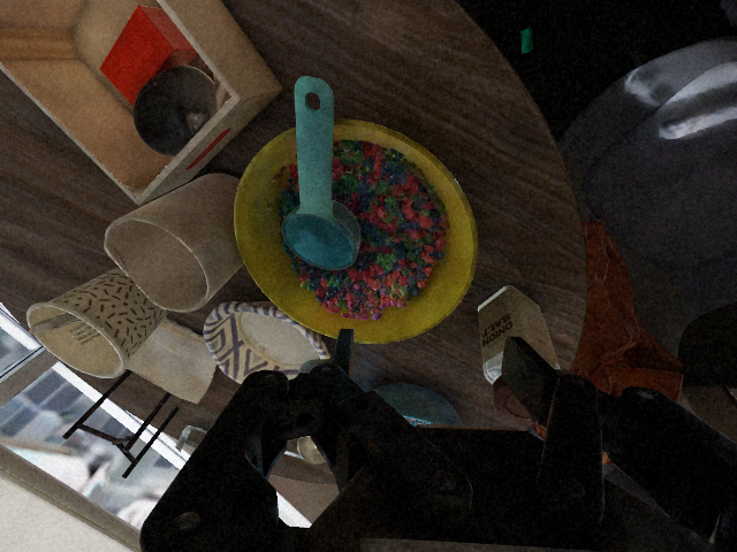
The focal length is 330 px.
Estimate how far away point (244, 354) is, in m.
0.41
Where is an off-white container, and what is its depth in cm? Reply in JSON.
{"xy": [169, 257], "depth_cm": 28.6}
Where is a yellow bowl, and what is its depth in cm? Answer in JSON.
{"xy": [260, 223], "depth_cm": 26.1}
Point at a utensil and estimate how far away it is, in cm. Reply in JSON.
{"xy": [313, 136], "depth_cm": 18.9}
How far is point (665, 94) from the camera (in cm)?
70.1
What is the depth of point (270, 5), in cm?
22.1
